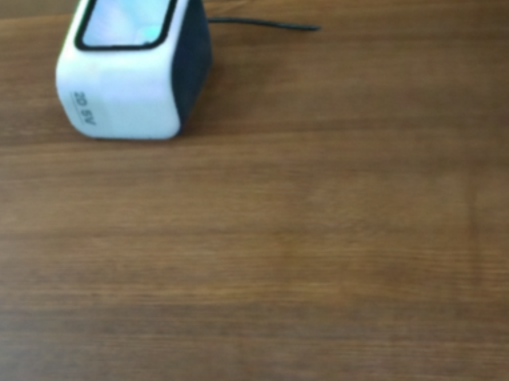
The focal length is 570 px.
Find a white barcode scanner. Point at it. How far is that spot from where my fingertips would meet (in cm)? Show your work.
Where the fingertips would meet: pixel (267, 277), depth: about 8.7 cm
White barcode scanner: pixel (152, 91), depth: about 39.3 cm
Ahead = object depth - fingertip depth = 39.3 - 8.7 = 30.6 cm
Right of the fingertips: about -10.5 cm
Down from the fingertips: about -8.8 cm
Straight-line distance = sqrt(ahead^2 + right^2 + down^2) = sqrt(30.6^2 + (-10.5)^2 + (-8.8)^2) = 33.5 cm
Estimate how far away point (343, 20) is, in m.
0.531
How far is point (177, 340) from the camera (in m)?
0.294
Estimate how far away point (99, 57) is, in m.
0.400
